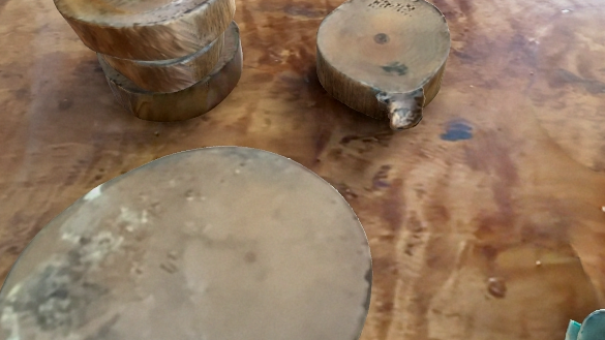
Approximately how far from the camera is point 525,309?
175 mm

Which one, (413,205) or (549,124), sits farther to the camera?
(549,124)

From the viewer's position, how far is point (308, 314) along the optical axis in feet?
0.305

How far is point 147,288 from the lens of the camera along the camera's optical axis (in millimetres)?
98

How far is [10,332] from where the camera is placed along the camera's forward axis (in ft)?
0.308

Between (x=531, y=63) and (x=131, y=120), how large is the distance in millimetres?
211

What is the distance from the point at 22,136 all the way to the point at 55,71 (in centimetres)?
4.5

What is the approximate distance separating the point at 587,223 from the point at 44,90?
27.0cm

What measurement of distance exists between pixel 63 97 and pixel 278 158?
0.581 ft

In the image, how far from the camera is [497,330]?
0.560ft

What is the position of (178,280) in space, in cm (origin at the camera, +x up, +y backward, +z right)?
(-2.4, -9.9, -2.7)

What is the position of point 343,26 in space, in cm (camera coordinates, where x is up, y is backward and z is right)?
(7.3, -23.7, 2.1)

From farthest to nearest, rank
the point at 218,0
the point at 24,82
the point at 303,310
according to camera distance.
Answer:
the point at 24,82 → the point at 218,0 → the point at 303,310

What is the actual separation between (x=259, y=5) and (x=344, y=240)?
0.712 ft

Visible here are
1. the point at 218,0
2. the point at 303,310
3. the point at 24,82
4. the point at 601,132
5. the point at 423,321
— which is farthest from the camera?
the point at 24,82

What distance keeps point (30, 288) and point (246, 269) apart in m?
0.047

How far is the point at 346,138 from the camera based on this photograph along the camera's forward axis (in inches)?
8.78

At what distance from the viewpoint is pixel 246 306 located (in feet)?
0.311

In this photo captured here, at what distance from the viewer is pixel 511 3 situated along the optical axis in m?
0.278

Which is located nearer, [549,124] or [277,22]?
[549,124]

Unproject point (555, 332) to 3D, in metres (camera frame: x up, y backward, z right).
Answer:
(-0.060, -0.170, 0.093)

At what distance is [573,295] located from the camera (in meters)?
0.178

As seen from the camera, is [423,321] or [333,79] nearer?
[423,321]
